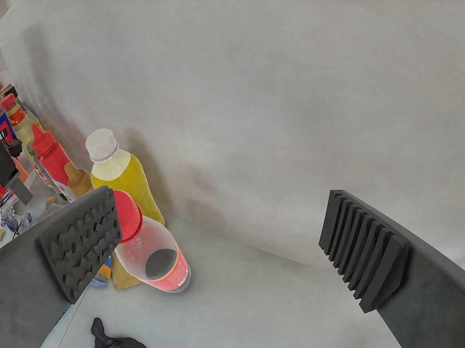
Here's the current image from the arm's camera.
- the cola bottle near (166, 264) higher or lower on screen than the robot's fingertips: lower
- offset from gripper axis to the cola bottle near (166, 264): 5.0 centimeters left, 8.0 centimeters down
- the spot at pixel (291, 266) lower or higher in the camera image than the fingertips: lower
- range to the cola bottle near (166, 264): 15.4 centimeters
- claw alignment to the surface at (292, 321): 10.2 centimeters right, 25.3 centimeters down
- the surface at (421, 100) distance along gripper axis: 2.1 centimeters
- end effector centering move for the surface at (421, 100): 12.1 centimeters right, 5.8 centimeters up
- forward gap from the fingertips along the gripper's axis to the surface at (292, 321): 11.4 centimeters
